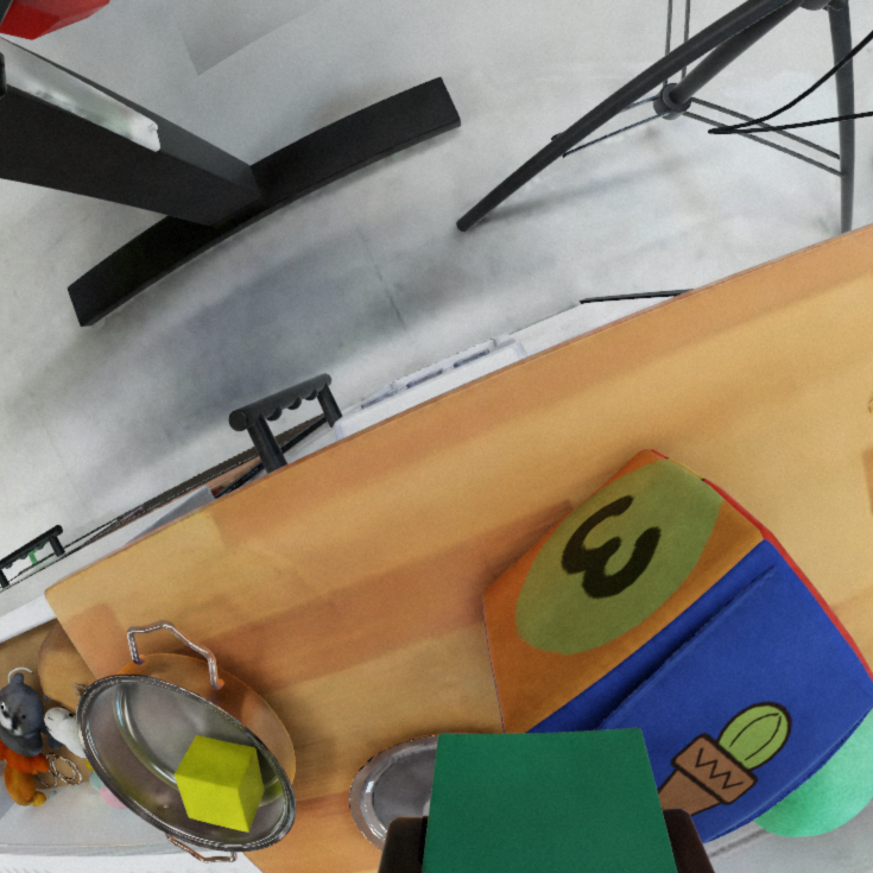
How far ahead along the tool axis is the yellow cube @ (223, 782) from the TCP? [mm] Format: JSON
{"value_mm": 109}
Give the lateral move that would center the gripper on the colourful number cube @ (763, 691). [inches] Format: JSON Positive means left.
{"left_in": -2.1}
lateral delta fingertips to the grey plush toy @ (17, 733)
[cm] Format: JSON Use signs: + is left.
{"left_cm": 33.5}
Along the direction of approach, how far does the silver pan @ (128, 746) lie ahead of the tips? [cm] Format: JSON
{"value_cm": 12.7}
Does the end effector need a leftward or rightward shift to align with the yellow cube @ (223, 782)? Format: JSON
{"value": "left"}
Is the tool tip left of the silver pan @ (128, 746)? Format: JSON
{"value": false}
